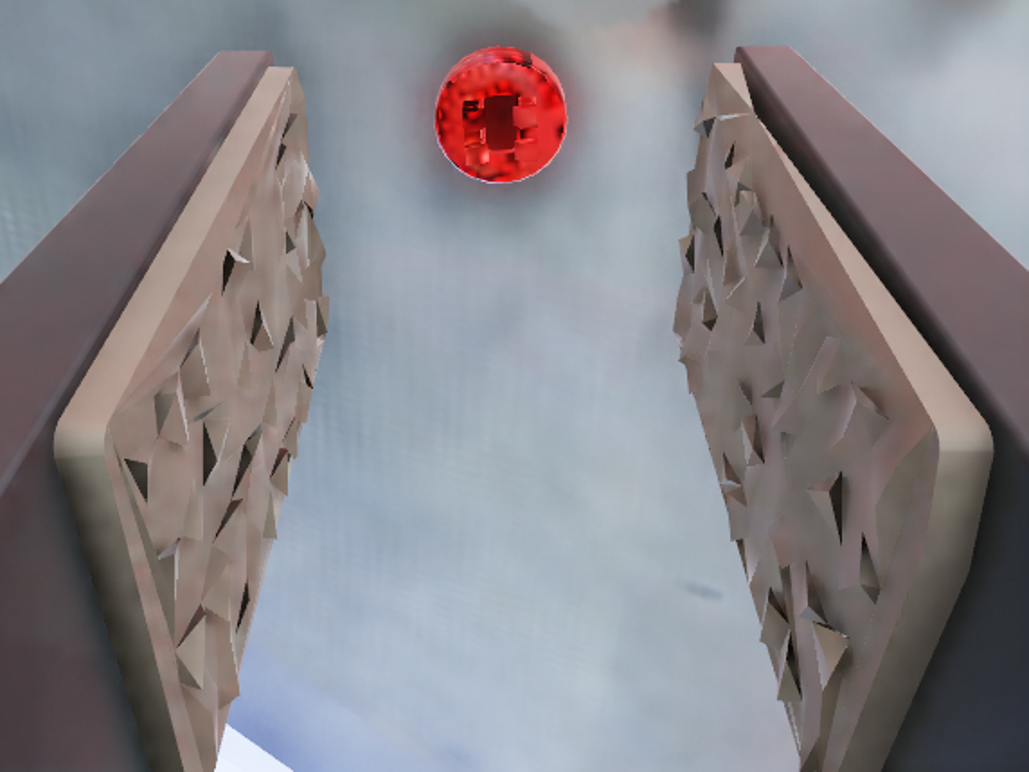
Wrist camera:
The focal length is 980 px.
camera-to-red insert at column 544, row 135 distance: 10 cm
